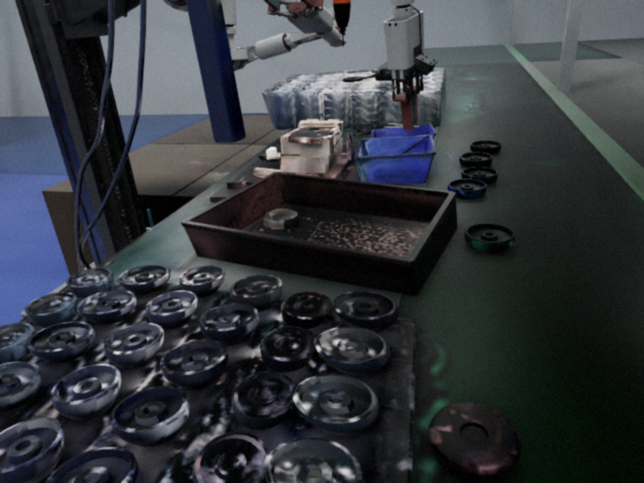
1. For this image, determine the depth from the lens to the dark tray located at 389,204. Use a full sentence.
The camera sees the dark tray located at 389,204 at a depth of 73.5 centimetres.
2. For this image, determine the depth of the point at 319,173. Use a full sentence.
The camera sees the point at 319,173 at a depth of 91.0 centimetres.
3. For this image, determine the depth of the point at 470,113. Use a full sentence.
The camera sees the point at 470,113 at a depth of 143.8 centimetres.
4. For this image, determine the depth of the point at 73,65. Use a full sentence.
The camera sees the point at 73,65 at a depth of 118.3 centimetres.
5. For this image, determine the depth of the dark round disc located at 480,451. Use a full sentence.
The camera sees the dark round disc located at 480,451 at a depth of 32.8 centimetres.
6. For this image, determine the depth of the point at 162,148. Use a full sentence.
The camera sees the point at 162,148 at a depth of 258.7 centimetres.
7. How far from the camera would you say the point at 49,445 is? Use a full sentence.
The distance between the lens and the point at 49,445 is 34.9 centimetres.
